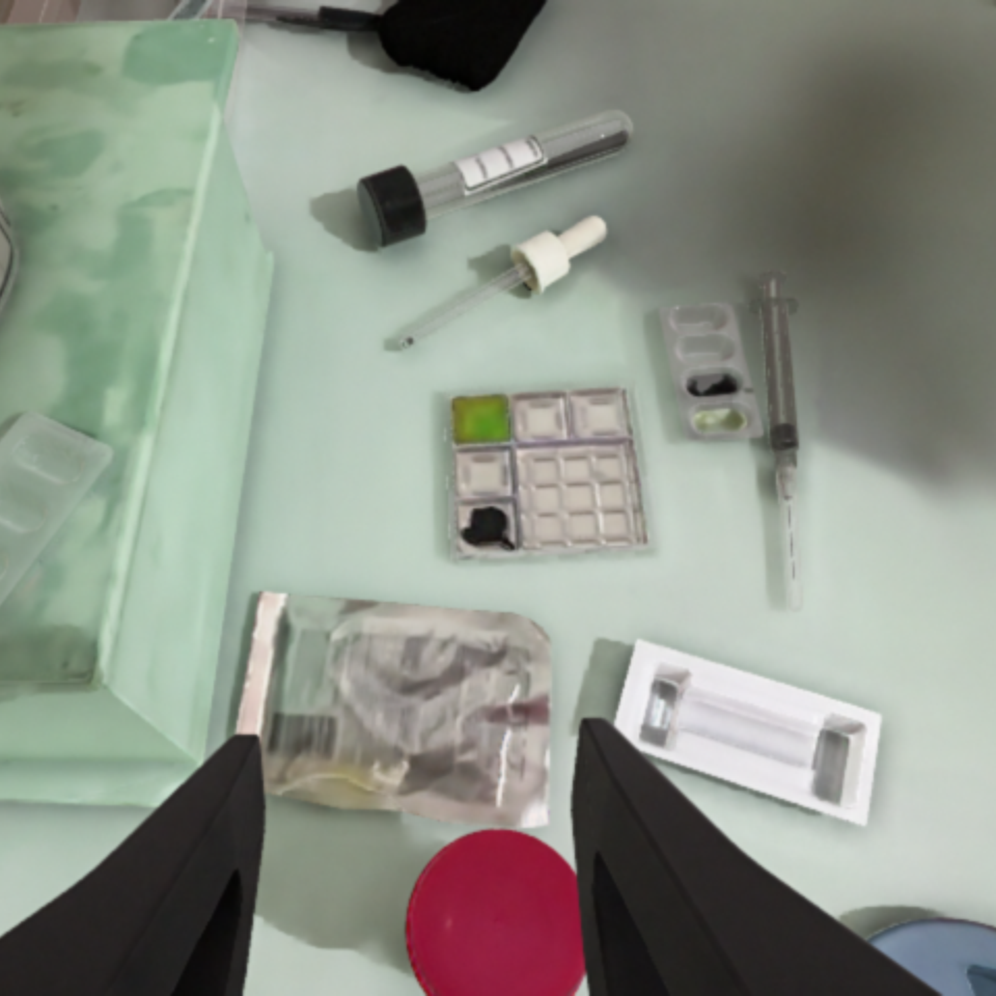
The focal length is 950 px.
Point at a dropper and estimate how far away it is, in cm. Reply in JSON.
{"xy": [536, 266], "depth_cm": 39.4}
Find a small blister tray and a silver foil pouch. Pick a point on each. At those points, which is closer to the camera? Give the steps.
Small blister tray: pixel (725, 389), depth ≈ 38.0 cm
Silver foil pouch: pixel (478, 727), depth ≈ 32.1 cm
Comparison: 32.1 < 38.0
Answer: silver foil pouch
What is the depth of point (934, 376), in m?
0.38
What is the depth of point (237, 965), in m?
0.10
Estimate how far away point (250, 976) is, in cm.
29.5
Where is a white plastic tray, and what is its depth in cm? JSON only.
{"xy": [669, 683], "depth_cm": 32.9}
